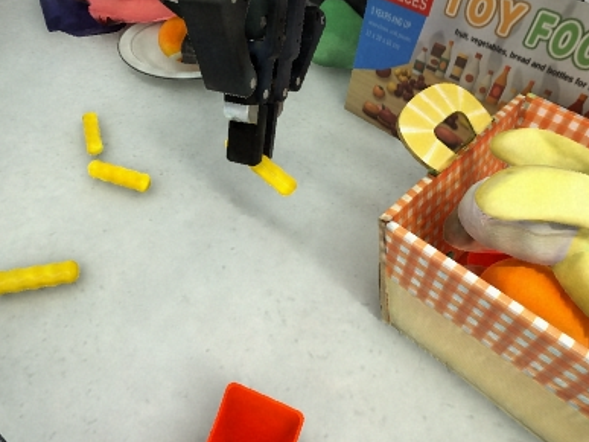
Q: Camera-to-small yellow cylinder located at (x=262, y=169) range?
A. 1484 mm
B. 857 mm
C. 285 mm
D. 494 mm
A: C
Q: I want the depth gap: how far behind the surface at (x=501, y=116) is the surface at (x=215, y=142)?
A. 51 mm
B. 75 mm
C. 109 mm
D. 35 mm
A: C
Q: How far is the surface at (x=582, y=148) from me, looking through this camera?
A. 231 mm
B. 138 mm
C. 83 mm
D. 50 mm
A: A
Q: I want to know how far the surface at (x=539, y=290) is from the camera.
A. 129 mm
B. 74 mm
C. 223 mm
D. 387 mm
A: C
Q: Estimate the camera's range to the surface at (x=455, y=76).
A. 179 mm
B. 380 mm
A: B
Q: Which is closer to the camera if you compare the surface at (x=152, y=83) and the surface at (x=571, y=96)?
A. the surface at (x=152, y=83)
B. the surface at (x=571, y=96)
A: B
